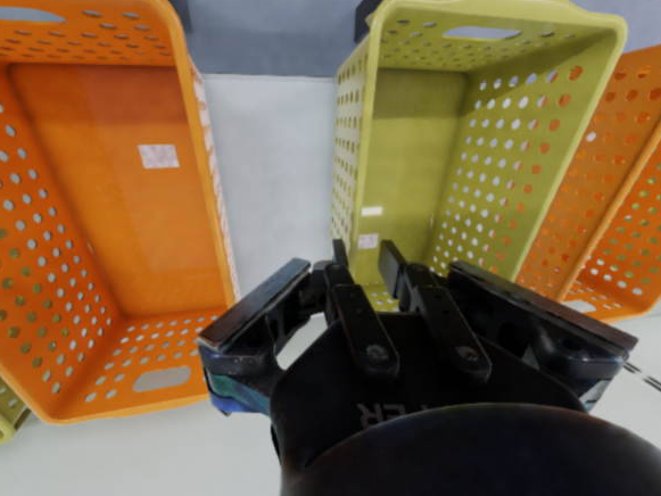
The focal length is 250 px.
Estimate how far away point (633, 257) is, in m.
0.321
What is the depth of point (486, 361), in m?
0.068
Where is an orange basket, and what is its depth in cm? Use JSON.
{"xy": [104, 125], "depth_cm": 21.4}
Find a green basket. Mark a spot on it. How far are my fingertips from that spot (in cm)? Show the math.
Where the fingertips would meet: pixel (361, 252), depth: about 17.0 cm
Green basket: pixel (380, 149), depth: about 26.9 cm
Ahead = object depth - fingertip depth = 26.9 - 17.0 = 9.9 cm
Right of the fingertips: about 4.0 cm
Down from the fingertips: about -10.7 cm
Total distance = sqrt(ahead^2 + right^2 + down^2) = sqrt(9.9^2 + 4.0^2 + (-10.7)^2) = 15.1 cm
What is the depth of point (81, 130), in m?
0.213
